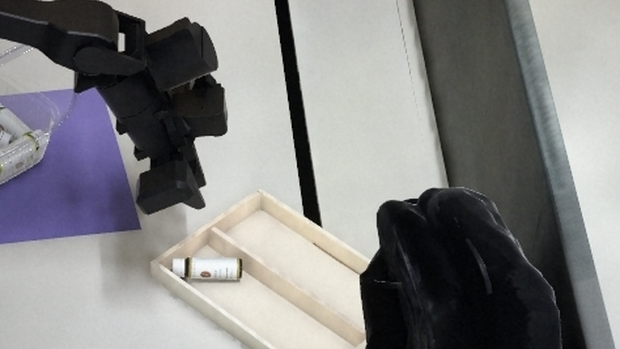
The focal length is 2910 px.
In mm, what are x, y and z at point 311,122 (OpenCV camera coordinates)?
(2, -63, 3504)

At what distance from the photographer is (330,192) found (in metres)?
3.411

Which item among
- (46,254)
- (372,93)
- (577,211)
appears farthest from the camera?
(372,93)

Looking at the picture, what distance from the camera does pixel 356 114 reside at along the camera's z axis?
352.0 centimetres

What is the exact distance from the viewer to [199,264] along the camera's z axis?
326.8cm

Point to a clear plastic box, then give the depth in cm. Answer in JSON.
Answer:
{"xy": [24, 89], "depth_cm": 326.6}

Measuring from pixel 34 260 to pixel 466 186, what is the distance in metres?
0.497

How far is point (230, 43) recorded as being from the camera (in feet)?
11.831

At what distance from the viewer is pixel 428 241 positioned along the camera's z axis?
106.99 inches

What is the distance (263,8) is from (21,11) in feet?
2.139

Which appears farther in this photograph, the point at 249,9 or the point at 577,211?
the point at 249,9

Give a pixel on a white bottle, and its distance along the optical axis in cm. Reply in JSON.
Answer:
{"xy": [220, 265], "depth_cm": 327.0}

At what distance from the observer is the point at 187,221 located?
335.8cm

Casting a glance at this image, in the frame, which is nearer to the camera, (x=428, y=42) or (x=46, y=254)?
(x=46, y=254)

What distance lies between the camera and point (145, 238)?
3.332 metres

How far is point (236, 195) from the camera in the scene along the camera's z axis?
11.144 ft

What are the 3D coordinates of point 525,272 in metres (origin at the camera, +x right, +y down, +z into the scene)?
(0.196, 0.089, 2.648)

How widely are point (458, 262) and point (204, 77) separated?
58.3 centimetres

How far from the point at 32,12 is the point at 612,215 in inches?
30.15
